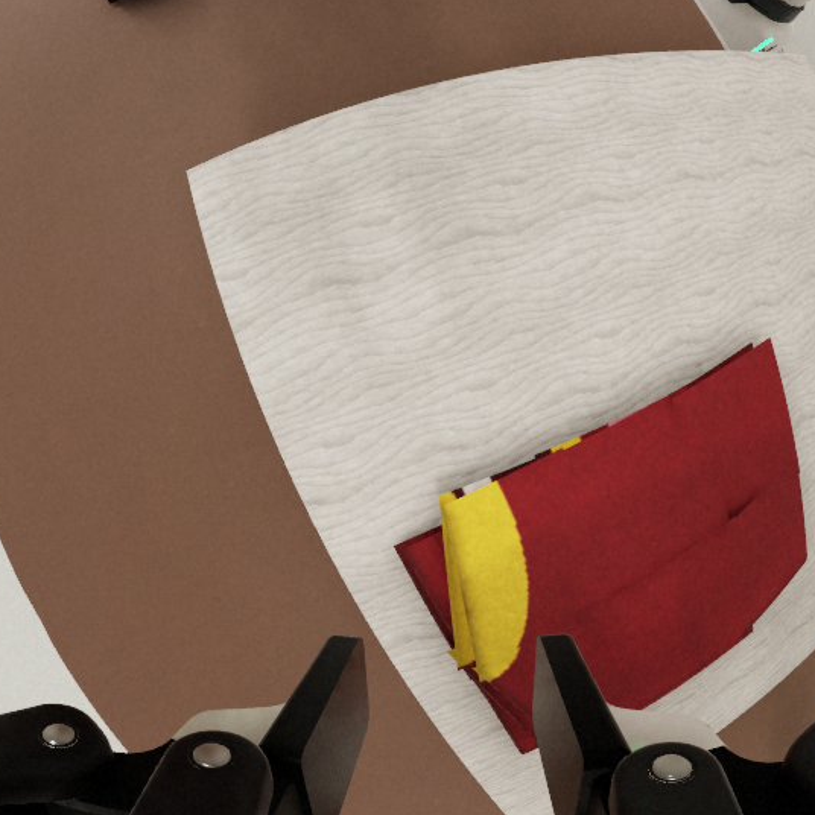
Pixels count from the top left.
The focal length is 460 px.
[request] Where does the spot at pixel column 429, row 662 sit, left or right, with respect to the gripper?
[reply] Left, I think.
[request] Where does the spot at pixel column 29, row 619 sit, left or right, with respect to the gripper?
[reply] Left, I think.
[request] Where does the spot at pixel column 88, row 396 sit, left or right, with respect to the gripper?
[reply] Left, I think.
[request] Which vertical adjustment, up or down in the camera picture, aims the jaws straight at the spot at pixel column 88, row 396?
[reply] Up.
[request] How far is the spot at pixel column 29, row 619 displaced vertically from the end effector's aim, in the end effector frame?
[reply] Approximately 14.1 cm down.
[request] Quick check: fingertips to the spot at pixel column 88, row 396, along the approach axis, how far?
[reply] Close to 17.0 cm.
